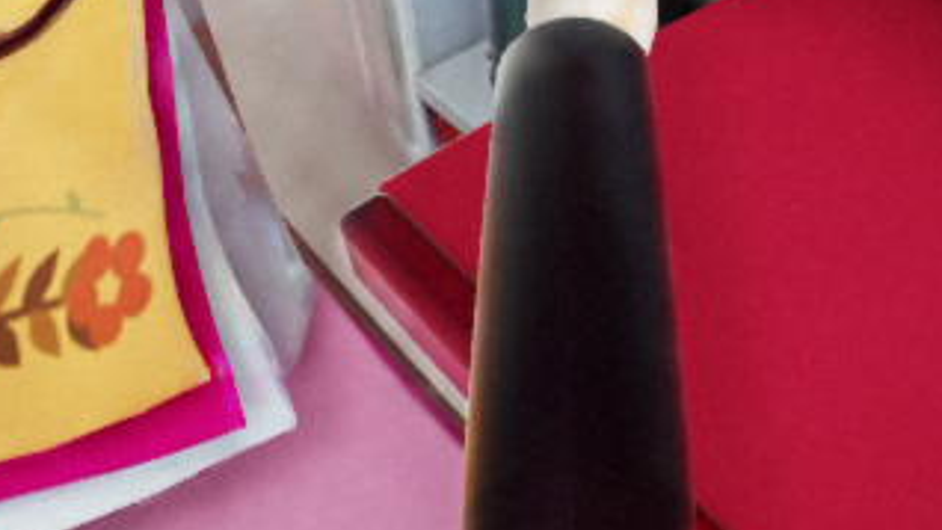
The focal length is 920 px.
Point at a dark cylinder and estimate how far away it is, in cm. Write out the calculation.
Position in the image: (579, 321)
Endpoints: (468, 411), (687, 411)
Apparent span = 687 - 468 = 219 px
Actual span ≈ 2.3 cm
Distance from the camera = focal length · actual span / apparent span = 920 · 2.3 / 219 = 9.7 cm
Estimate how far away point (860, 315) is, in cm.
16.5
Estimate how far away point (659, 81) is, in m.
0.201
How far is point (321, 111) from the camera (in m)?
0.695
